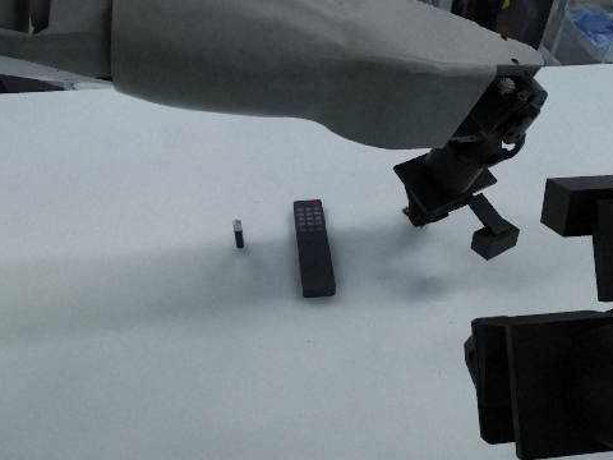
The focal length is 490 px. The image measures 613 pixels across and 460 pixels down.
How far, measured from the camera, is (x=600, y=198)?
232 mm

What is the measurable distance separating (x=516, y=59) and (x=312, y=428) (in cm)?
36.2

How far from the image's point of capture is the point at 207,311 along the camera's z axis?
1.782ft

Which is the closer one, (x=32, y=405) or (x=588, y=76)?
(x=32, y=405)

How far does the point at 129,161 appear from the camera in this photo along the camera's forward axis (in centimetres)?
73.6

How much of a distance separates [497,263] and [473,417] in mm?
203

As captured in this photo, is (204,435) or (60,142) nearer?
(204,435)

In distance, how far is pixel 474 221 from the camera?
63.8 centimetres

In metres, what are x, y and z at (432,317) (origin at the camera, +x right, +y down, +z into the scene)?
(0.137, 0.095, 0.533)

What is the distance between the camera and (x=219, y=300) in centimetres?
55.3

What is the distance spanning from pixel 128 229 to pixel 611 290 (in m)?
0.55

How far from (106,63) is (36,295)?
341 mm

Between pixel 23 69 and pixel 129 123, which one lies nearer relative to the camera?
pixel 23 69

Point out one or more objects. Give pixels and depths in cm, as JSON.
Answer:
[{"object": "dark grey remote control", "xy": [314, 254], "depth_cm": 58.1}]

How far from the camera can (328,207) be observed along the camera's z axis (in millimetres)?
660

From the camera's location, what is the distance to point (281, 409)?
0.46m

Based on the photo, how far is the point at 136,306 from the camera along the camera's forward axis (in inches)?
21.63

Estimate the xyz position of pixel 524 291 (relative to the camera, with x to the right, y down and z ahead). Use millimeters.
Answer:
(250, 71, 556)
